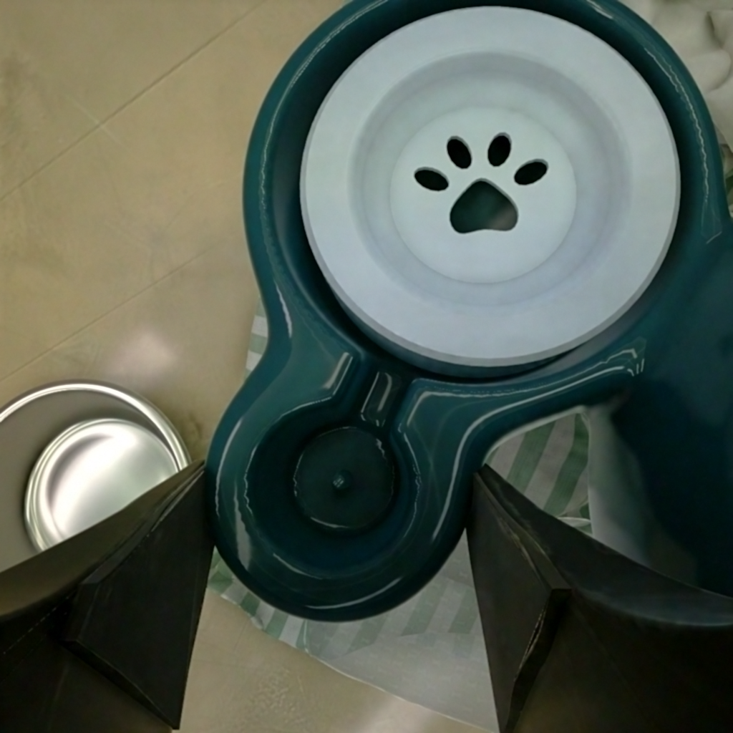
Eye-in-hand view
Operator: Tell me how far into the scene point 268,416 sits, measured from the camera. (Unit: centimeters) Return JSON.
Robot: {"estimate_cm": 13.9}
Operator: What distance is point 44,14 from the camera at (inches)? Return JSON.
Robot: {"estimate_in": 13.9}
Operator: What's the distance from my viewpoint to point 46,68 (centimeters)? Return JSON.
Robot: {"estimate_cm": 34.9}
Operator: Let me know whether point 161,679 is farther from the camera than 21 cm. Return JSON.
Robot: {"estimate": false}
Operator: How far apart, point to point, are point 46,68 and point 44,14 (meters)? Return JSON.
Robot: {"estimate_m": 0.033}
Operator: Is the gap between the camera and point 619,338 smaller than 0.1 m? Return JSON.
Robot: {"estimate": false}
